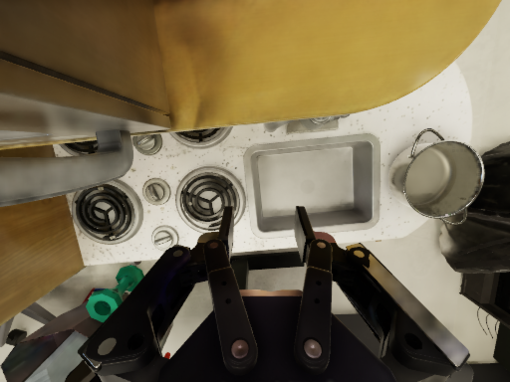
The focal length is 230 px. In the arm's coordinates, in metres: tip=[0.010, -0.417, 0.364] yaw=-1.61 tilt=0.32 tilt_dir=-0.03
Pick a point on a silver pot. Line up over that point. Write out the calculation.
Silver pot: at (450, 174)
Going straight down, the gripper lands at: (258, 170)
Error right in the picture ≈ 0.356 m
Error up in the picture ≈ -0.001 m
Picture right, in the arm's axes = (cos(yaw), sin(yaw)) = (cos(-1.61), sin(-1.61)) = (-0.039, -0.999)
Picture up, in the arm's axes = (-sin(yaw), cos(yaw)) = (0.999, -0.039)
Move = error right · picture right + error up · picture up = 0.356 · (-0.039, -0.999) + (-0.001) · (0.999, -0.039) = (-0.015, -0.356) m
New position = tip + move = (0.010, -0.417) + (-0.015, -0.356) = (-0.005, -0.773) m
Distance to move = √((-0.015)² + (-0.356)²) = 0.356 m
Lined up before moving (within 0.02 m)? 0.356 ≥ 0.02, so no
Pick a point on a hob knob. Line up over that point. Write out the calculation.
Hob knob: at (153, 189)
Going straight down, the gripper lands at: (258, 170)
Error right in the picture ≈ -0.196 m
Error up in the picture ≈ -0.026 m
Picture right, in the arm's axes = (cos(yaw), sin(yaw)) = (cos(-1.61), sin(-1.61)) = (-0.039, -0.999)
Picture up, in the arm's axes = (-sin(yaw), cos(yaw)) = (0.999, -0.039)
Move = error right · picture right + error up · picture up = -0.196 · (-0.039, -0.999) + (-0.026) · (0.999, -0.039) = (-0.018, 0.197) m
New position = tip + move = (0.010, -0.417) + (-0.018, 0.197) = (-0.008, -0.220) m
Distance to move = √((-0.018)² + 0.197²) = 0.198 m
Lined up before moving (within 0.02 m)? 0.198 ≥ 0.02, so no
